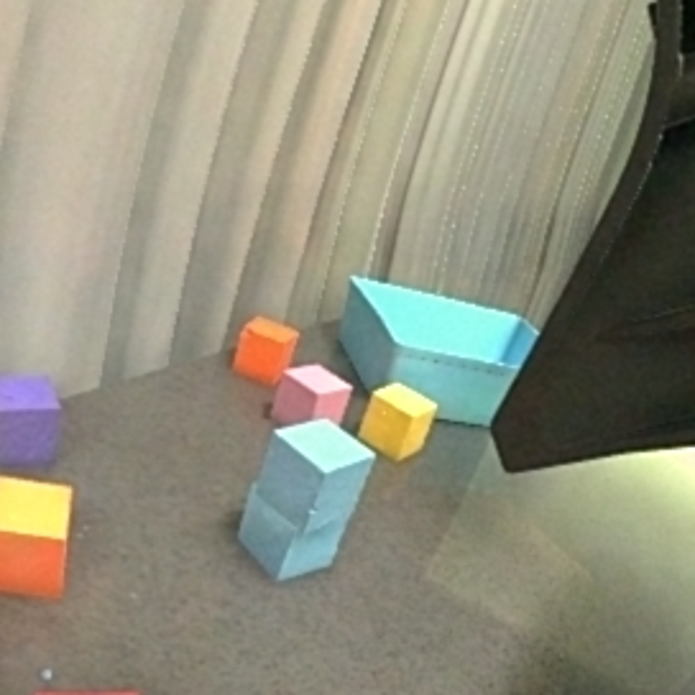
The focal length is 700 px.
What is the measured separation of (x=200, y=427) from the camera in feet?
2.430

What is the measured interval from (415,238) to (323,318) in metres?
0.261

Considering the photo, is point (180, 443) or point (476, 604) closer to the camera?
point (476, 604)

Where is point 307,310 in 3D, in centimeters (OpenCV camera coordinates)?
(-6.3, -5.9, 110.4)

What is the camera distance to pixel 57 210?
1.971 feet

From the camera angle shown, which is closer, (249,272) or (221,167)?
(221,167)

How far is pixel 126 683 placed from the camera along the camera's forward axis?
0.412 m

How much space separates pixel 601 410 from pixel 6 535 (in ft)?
1.394

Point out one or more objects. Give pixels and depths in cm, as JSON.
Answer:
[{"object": "purple block", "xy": [8, 425], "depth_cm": 55.6}, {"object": "blue block", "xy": [325, 458], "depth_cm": 52.7}, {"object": "orange block", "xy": [11, 558], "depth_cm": 43.5}, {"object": "yellow block", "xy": [389, 417], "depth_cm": 80.1}]

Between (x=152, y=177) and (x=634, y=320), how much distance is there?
2.209 ft

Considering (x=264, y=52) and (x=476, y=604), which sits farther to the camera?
(x=264, y=52)

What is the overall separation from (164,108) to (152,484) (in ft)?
1.256

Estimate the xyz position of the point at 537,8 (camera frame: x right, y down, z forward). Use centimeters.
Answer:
(39.3, -71.8, 131.6)

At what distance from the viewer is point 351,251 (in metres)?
1.141

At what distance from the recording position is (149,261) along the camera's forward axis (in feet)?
2.480

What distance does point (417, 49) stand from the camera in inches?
39.57

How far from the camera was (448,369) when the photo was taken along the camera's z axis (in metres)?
0.901

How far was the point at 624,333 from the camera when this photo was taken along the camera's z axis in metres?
0.123
